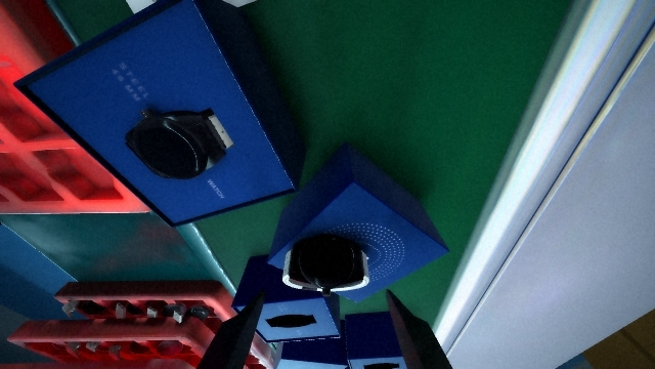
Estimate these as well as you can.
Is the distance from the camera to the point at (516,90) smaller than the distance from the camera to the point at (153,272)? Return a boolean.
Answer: True
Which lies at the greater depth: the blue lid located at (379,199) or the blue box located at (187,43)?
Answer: The blue lid
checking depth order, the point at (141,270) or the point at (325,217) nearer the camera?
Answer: The point at (325,217)
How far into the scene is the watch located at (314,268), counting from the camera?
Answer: 151 millimeters
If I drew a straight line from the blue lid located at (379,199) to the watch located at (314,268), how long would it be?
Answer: 71 millimeters
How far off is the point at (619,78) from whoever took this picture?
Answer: 170 millimeters
